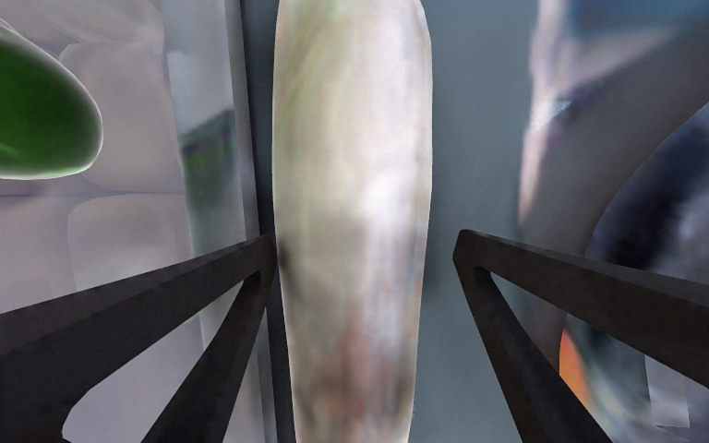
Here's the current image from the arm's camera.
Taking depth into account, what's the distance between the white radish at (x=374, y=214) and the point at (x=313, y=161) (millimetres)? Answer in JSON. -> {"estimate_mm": 27}
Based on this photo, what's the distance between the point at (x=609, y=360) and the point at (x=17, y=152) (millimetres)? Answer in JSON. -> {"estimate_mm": 221}
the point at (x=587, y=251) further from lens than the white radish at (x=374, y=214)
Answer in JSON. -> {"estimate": true}
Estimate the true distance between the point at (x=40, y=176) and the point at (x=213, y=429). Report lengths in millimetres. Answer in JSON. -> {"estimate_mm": 108}
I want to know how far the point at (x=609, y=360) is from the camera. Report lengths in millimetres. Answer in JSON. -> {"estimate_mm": 84}
